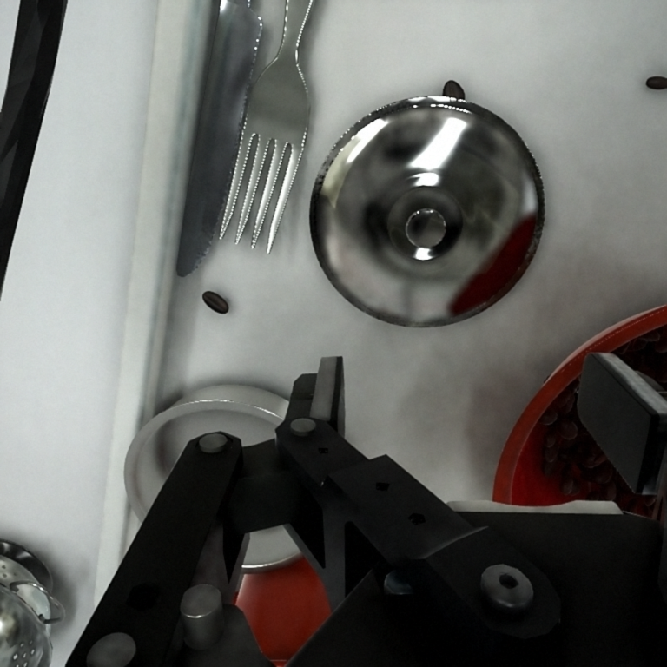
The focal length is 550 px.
Find the depth of the knife near (239, 67). Round it. 0.20 metres
Which of the two, the fork near (276, 102) or the spot at pixel (386, 655), is further from the camera? The fork near (276, 102)
Measure the straight-line distance from the spot at pixel (386, 655) to the knife near (239, 67). Round it. 0.20 metres
Give me the direct distance from the spot at pixel (85, 266) to the fork near (276, 102). Round it. 0.12 metres
Which is closer: the spot at pixel (514, 499), the spot at pixel (452, 425)? The spot at pixel (514, 499)
Depth-wise, the spot at pixel (85, 266) or the spot at pixel (180, 186): which comes first? The spot at pixel (180, 186)
